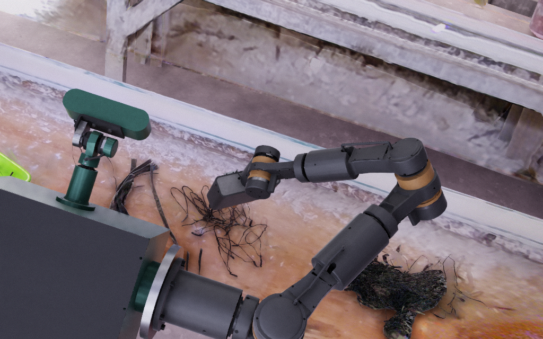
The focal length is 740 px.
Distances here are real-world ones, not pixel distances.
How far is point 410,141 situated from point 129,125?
483 millimetres

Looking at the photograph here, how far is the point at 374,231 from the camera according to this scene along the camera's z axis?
1.227 m

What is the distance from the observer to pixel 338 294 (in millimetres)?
1698

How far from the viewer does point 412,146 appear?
1.256 meters

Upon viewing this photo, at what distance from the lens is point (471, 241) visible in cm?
191.5

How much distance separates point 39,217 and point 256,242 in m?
0.676

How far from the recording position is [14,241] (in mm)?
1193

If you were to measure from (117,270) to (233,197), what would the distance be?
0.434 m

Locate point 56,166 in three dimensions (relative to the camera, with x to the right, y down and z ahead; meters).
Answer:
(-0.531, -0.007, 1.821)

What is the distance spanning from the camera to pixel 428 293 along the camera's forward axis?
170.2cm

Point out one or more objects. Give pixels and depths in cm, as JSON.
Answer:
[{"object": "long dark strip", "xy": [151, 184], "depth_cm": 183.4}]

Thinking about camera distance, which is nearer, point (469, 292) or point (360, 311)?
point (360, 311)

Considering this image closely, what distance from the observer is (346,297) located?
169.7cm

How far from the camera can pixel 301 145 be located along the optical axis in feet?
6.508

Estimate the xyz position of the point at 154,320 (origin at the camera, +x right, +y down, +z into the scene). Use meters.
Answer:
(-0.193, 0.248, 1.213)

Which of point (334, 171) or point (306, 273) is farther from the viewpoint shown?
point (306, 273)

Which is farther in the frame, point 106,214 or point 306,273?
point 306,273

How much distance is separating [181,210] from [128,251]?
24.23 inches
